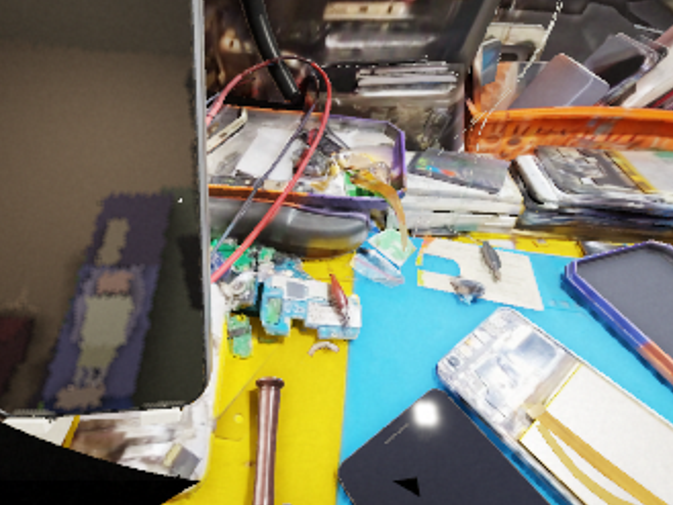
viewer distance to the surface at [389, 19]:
263 millimetres
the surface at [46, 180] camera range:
88 millimetres
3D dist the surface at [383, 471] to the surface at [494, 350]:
102 millimetres
